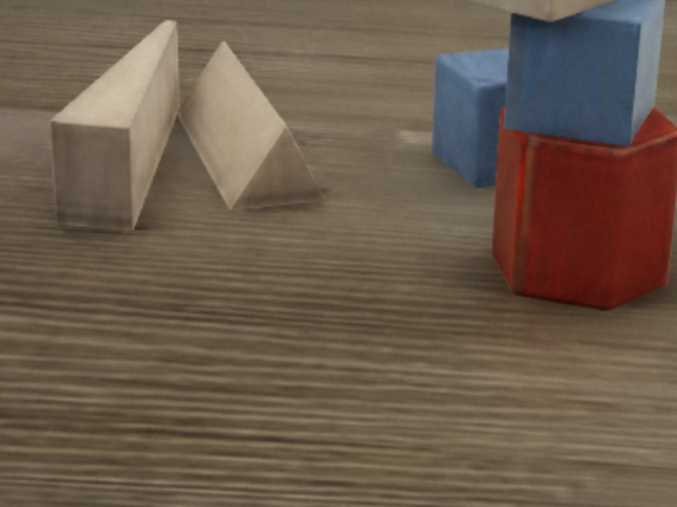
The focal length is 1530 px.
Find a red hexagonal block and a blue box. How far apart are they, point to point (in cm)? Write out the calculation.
Red hexagonal block: at (555, 247), depth ≈ 34.7 cm
Blue box: at (600, 86), depth ≈ 33.4 cm
Gap across the image ≈ 3.7 cm
Depth gap = 34.7 - 33.4 = 1.3 cm
Total distance = √(gap across the image² + depth gap²) = √(3.7² + 1.3²) = 3.9 cm
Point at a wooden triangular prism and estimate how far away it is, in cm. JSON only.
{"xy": [234, 113], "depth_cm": 41.9}
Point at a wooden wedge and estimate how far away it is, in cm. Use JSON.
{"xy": [108, 135], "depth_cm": 36.6}
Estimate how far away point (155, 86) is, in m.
0.408
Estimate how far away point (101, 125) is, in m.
0.366
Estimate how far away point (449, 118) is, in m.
0.423
